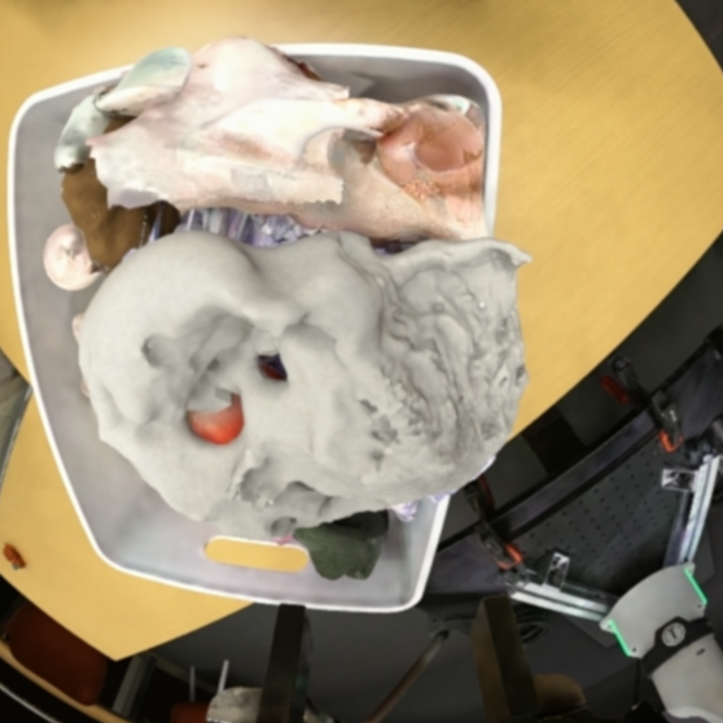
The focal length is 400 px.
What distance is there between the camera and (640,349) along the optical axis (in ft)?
3.770

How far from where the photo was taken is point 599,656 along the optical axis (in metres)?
0.679

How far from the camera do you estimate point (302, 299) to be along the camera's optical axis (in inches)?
4.61

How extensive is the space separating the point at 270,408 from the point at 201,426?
0.051 meters

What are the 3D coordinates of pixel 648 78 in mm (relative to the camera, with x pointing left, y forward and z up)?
(-294, 253, 284)

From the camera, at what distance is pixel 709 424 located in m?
0.405

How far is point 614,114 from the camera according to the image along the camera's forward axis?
10.79 inches

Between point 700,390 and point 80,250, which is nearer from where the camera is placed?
point 80,250

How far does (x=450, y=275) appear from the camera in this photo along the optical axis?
0.176 meters

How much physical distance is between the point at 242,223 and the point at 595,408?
1414mm

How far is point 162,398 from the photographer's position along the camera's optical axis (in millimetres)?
137

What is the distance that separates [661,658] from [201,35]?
923 mm

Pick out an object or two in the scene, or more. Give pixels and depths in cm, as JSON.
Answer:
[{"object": "crumpled grey-white mass", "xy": [430, 363], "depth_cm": 15.5}, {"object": "steel cup", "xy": [721, 436], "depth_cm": 37.9}]

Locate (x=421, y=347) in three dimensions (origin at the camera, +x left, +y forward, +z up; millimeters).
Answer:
(-24, 157, 5)

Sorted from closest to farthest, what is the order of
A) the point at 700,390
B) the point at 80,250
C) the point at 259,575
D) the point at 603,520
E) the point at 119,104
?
the point at 119,104
the point at 80,250
the point at 259,575
the point at 700,390
the point at 603,520

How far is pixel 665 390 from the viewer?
0.386m

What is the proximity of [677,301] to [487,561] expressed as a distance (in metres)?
1.208

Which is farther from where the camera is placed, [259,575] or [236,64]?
[259,575]
